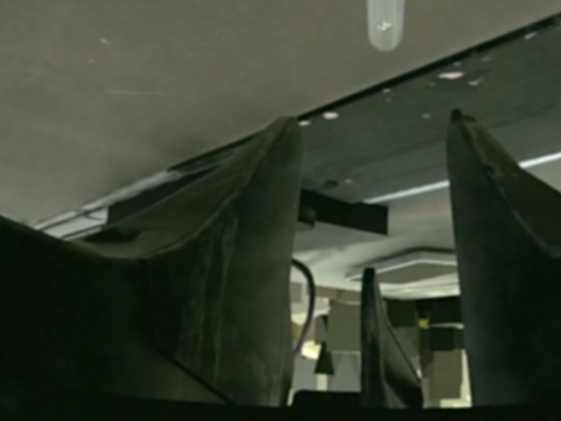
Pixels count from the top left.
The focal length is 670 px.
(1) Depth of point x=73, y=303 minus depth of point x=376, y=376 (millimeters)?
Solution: Approximately -192mm.
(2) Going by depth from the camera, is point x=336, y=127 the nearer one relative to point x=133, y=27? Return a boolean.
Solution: False
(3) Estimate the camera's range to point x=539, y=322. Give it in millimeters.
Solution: Approximately 74mm.
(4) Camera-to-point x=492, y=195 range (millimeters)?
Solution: Approximately 99mm.
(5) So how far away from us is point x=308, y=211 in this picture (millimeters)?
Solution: Approximately 412mm.
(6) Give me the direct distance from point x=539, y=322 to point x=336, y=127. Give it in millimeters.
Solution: Approximately 251mm.
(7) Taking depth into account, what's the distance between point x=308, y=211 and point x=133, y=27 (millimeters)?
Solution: Approximately 198mm.
